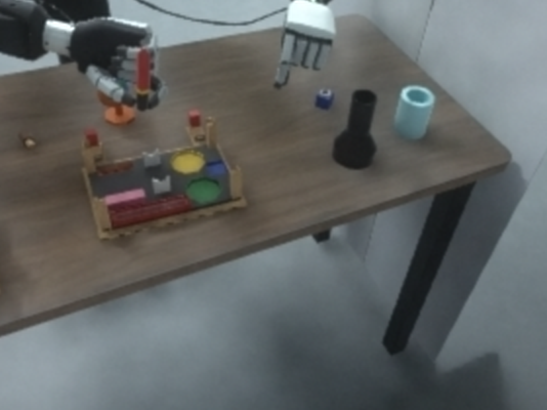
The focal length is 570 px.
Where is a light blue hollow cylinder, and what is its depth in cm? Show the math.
Pixel: (413, 118)
Opposite edges: (406, 138), (420, 88)
Apparent size = √((420 - 406)² + (138 - 88)²) = 52 px
Physical size ≈ 9.9 cm
Distance from the camera = focal length · physical size / apparent size = 570 · 9.9 / 52 = 108.5 cm
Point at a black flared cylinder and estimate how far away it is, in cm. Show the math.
Pixel: (358, 139)
Opposite edges: (354, 91), (354, 169)
Apparent size = 169 - 91 = 78 px
Physical size ≈ 13.7 cm
Distance from the camera = focal length · physical size / apparent size = 570 · 13.7 / 78 = 100.1 cm
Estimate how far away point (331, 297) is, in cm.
175.7
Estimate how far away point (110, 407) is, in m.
1.465
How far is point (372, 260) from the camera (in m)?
1.793
